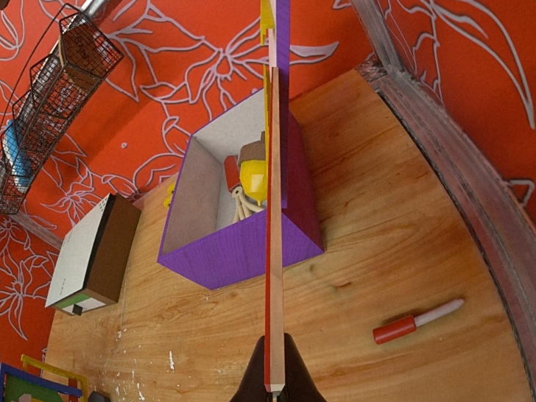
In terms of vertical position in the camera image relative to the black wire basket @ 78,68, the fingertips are further down.
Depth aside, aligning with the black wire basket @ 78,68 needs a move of 0.264 m to the left and 0.141 m up.
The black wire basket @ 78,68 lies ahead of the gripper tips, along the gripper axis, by 0.259 m.
